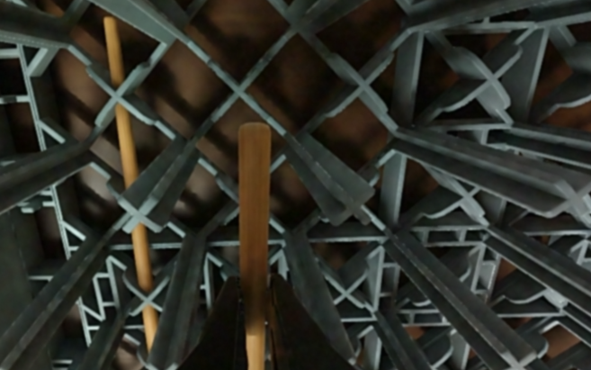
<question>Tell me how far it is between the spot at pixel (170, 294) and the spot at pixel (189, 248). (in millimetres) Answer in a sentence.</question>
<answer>The straight-line distance between the spot at pixel (170, 294) and the spot at pixel (189, 248) is 36 millimetres.</answer>
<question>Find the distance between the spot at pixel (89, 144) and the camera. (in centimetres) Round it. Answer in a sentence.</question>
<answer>Along the camera's viewing axis, the spot at pixel (89, 144) is 13 centimetres out.</answer>
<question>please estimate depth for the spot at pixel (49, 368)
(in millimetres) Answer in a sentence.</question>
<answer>The distance between the lens and the spot at pixel (49, 368) is 166 millimetres.</answer>
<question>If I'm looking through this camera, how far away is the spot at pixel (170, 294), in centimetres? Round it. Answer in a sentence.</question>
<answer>Looking through the camera, the spot at pixel (170, 294) is about 11 centimetres away.</answer>
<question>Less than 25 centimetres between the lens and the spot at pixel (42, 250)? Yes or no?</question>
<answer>Yes.</answer>
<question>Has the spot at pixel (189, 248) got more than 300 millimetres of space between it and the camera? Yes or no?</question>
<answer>No.</answer>
